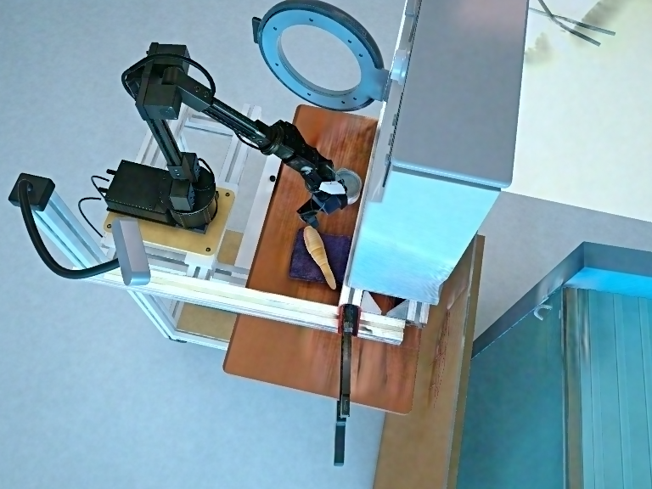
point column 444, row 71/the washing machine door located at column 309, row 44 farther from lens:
the washing machine door located at column 309, row 44
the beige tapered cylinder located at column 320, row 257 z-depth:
110.5 cm
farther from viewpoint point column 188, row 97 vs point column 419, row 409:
point column 419, row 409
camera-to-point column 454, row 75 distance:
72.7 cm
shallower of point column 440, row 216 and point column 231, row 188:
point column 440, row 216
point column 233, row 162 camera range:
119.3 cm
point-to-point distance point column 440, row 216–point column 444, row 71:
18.1 cm
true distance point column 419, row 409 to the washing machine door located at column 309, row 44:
73.3 cm
